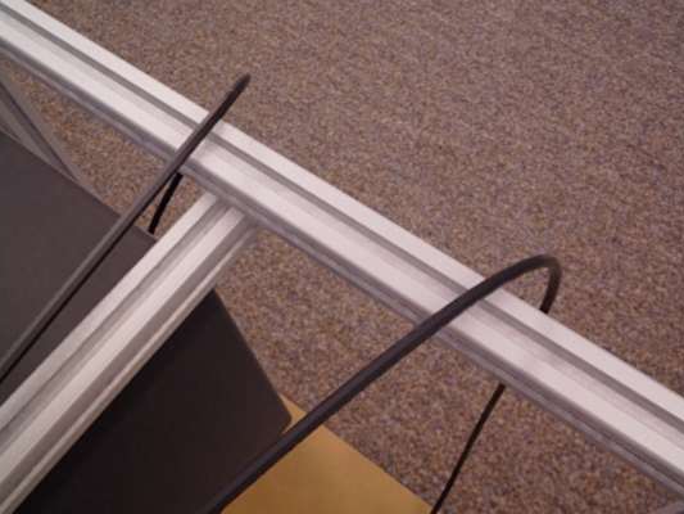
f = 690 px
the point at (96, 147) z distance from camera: 91.9 cm.
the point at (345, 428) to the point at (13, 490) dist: 51.4 cm.
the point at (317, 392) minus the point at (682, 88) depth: -14.1 cm.
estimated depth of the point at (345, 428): 72.0 cm.
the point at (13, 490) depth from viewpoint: 22.9 cm.
